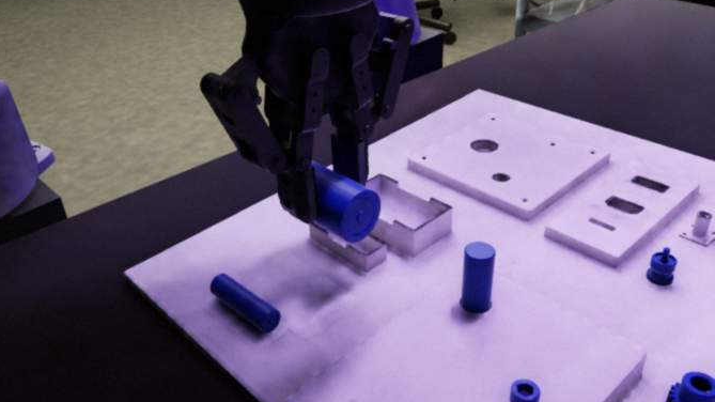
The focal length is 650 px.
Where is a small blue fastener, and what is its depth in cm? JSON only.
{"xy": [529, 398], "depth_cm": 28.7}
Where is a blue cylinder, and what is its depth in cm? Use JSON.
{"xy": [483, 257], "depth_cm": 33.8}
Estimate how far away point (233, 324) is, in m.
0.38
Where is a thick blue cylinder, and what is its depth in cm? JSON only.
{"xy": [339, 197], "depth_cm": 37.0}
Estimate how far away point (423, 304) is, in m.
0.36
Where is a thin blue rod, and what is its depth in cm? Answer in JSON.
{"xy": [241, 305], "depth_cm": 37.8}
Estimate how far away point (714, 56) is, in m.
0.67
